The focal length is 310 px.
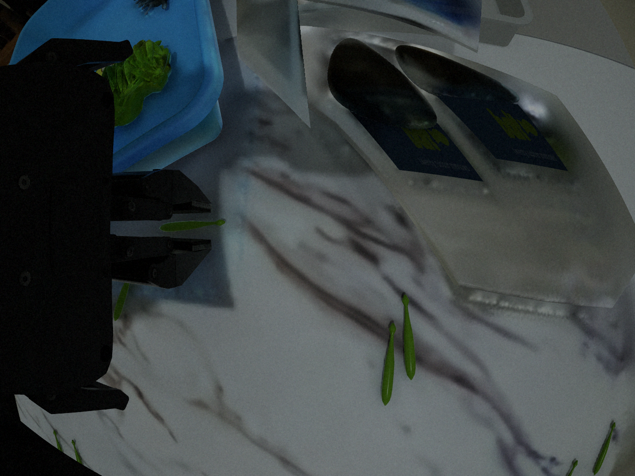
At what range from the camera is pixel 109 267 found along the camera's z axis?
0.065 m

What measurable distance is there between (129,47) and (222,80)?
5.1 cm

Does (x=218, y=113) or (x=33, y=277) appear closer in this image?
(x=33, y=277)

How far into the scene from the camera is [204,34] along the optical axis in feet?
0.412

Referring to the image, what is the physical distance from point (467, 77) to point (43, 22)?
43.6 centimetres

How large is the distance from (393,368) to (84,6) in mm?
453

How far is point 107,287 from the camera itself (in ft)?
0.209

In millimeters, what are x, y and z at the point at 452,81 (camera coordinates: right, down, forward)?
(73, -85, 143)

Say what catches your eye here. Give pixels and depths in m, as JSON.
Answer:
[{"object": "green soft lure", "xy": [175, 225], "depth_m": 0.170}]

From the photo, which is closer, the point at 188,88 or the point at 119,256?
the point at 119,256

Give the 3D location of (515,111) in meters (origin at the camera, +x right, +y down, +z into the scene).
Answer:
(0.110, -0.070, 0.138)

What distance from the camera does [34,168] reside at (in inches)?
1.60

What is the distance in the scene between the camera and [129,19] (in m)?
0.207

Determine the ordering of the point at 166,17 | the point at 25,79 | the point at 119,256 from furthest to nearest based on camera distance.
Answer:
the point at 166,17 → the point at 119,256 → the point at 25,79

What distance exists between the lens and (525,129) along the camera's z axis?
0.136 metres

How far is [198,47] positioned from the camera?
0.613ft

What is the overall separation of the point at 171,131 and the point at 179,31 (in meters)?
0.145

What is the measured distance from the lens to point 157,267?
10.9 cm
